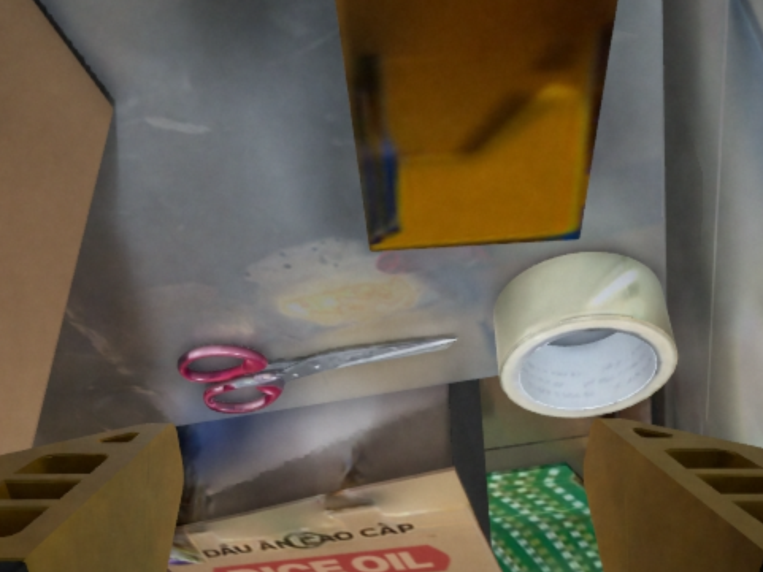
In the direction the gripper is pointing, how far off is the white tape roll @ (592, 384)?
A) 29.5 cm
B) 15.0 cm
C) 114.1 cm
D) 58.0 cm
Answer: A)
Is the target, the scissors @ (256, 374), left or right of where the fingers are?
A) right
B) left
Answer: B)
Tell me how much farther the gripper must advance to line up with the scissors @ (256, 374).
A) 142.2 cm
B) 33.7 cm
C) 69.2 cm
D) 16.4 cm
Answer: B)
Along the approach axis only, how far from the fingertips to the spot at pixel (35, 333)?
A) 13.0 cm
B) 7.4 cm
C) 4.2 cm
D) 2.3 cm
Answer: A)
Need the left-right offset of the spot at pixel (35, 333) wrt the fingertips.
A) left 12.1 cm
B) right 12.1 cm
Answer: A)
lateral delta fingertips to the white tape roll @ (592, 384)
A) right 13.4 cm
B) left 13.4 cm
Answer: A)
What is the separation between the fingertips and the spot at pixel (102, 241)?
A) 66.8 cm
B) 34.3 cm
C) 130.1 cm
Answer: B)
